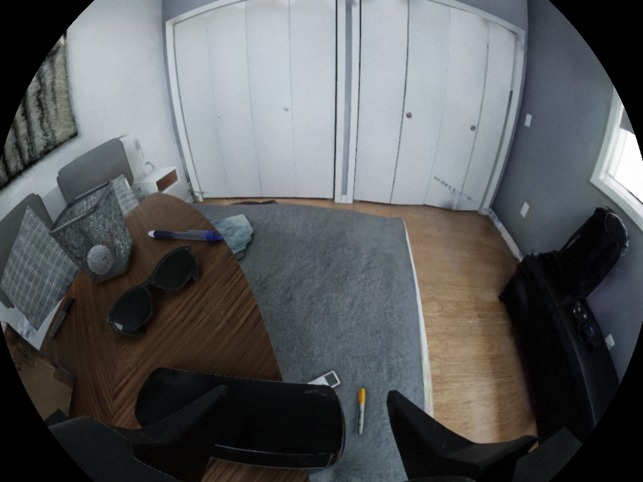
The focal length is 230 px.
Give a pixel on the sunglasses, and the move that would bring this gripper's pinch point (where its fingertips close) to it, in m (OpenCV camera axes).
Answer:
(140,304), offset (-0.182, -0.018, 0.080)

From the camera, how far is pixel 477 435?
2.094ft

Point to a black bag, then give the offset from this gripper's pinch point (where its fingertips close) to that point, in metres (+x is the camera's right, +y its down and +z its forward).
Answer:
(572, 264), offset (1.420, 0.048, 0.615)

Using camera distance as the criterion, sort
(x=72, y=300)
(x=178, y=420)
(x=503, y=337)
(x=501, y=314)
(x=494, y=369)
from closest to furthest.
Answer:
(x=178, y=420), (x=72, y=300), (x=494, y=369), (x=503, y=337), (x=501, y=314)

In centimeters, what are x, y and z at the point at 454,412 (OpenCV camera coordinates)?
(65.9, 84.9, 77.1)

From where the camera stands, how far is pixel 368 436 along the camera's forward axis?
1.422 ft

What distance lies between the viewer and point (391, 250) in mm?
1015

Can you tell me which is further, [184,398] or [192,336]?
[192,336]

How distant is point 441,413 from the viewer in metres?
0.781

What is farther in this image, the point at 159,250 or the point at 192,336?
the point at 159,250

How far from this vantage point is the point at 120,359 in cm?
14.7

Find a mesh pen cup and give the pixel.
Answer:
[124, 255]

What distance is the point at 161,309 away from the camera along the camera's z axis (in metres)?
0.200

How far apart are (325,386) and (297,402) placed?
25 millimetres

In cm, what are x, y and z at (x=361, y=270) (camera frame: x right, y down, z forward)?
(16.1, 11.8, 90.8)

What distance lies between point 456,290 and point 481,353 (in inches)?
19.41

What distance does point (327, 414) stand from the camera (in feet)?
0.385

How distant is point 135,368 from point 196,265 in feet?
0.449

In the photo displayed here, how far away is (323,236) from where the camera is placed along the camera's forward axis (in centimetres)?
107.4

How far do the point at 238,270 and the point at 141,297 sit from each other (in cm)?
11.8
